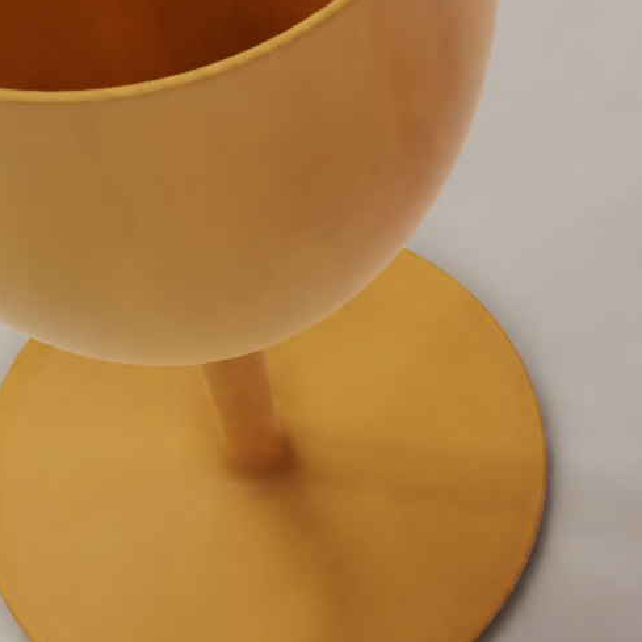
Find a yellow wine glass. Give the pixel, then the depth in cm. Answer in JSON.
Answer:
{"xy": [118, 118], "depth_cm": 44.5}

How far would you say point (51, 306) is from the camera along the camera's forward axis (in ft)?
1.595

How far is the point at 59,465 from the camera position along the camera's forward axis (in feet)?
1.989

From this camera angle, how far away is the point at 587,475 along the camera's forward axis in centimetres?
60.2

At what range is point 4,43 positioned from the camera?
0.540 meters

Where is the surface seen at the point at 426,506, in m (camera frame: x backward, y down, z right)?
(-0.598, 0.024, 0.014)

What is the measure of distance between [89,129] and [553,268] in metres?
0.179

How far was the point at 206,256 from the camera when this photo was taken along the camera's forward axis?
0.474m

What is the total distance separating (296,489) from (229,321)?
0.357ft

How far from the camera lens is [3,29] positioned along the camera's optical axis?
1.771 feet

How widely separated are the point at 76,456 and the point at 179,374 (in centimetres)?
1.8

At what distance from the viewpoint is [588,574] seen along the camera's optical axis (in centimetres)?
59.6

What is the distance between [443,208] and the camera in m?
0.624

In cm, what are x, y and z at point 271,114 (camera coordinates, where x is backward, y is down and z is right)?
(-45.4, -2.1, -0.5)
